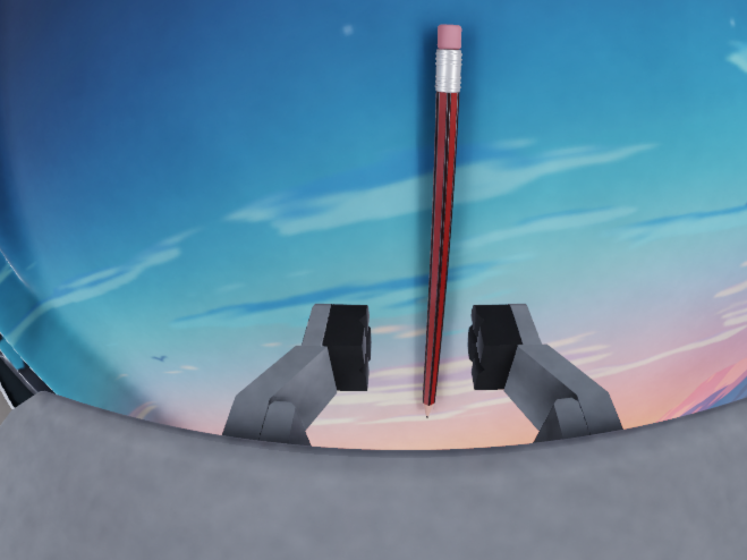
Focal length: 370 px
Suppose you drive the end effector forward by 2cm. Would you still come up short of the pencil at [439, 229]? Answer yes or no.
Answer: Yes.
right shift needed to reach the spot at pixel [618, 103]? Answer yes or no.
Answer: Yes.
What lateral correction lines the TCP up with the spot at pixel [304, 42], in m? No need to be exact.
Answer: My estimate is 0.03m to the left.
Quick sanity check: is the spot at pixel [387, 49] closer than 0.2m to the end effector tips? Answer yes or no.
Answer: Yes.
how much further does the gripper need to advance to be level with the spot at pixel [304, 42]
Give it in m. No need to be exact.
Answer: About 0.04m.
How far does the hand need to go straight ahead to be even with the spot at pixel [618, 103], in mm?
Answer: Close to 37mm.
